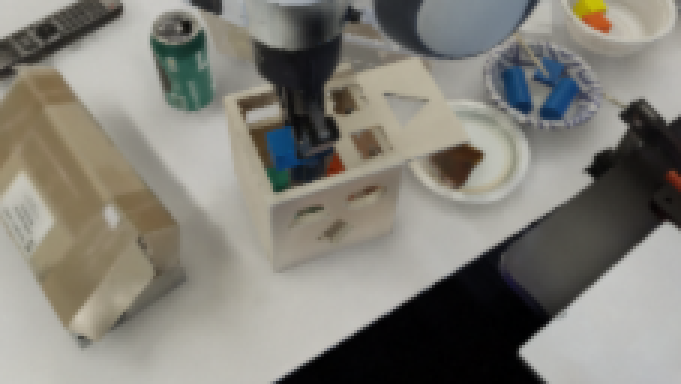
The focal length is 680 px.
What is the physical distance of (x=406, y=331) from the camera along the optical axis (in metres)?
1.504

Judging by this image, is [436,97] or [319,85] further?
[436,97]

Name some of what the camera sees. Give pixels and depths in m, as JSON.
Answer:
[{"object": "wooden shape sorter box", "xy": [295, 241], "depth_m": 0.698}, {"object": "brown package", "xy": [67, 196], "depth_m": 0.670}]

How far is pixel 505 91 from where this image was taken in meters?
0.873

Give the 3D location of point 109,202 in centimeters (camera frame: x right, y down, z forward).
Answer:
(-21.8, 0.8, 64.7)

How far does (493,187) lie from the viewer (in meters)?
0.802

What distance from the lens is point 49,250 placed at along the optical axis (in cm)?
67.3

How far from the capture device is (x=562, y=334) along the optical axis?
0.553 meters

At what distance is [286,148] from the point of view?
66.0 centimetres

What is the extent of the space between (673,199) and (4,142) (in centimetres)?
66.8

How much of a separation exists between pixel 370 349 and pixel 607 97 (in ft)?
2.624

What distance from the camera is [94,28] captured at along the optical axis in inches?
35.99

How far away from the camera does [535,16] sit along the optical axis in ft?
3.154

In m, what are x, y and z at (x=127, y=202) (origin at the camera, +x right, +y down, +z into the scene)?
(-0.202, 0.009, 0.650)

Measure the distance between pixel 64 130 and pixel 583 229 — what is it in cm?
50.9

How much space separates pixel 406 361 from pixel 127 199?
37.45 inches
